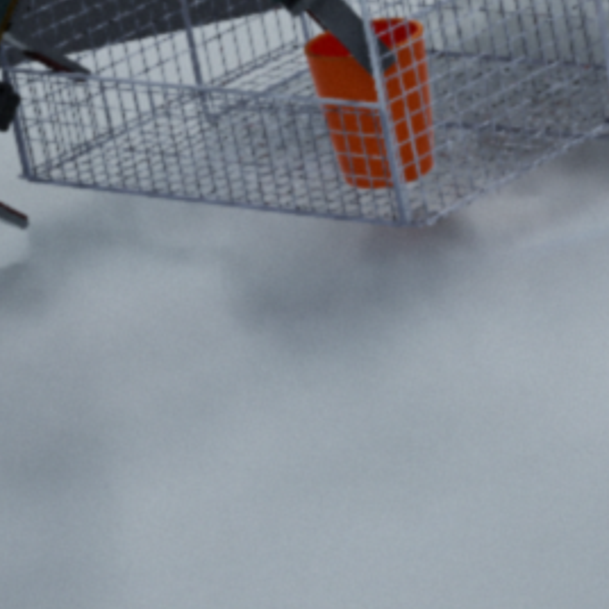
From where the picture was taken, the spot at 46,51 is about 3.01 m away.
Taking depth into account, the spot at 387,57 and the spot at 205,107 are 0.35 m apart.
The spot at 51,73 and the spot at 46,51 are 0.02 m apart.
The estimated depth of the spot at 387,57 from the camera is 2.88 m.
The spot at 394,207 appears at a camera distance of 2.89 m.
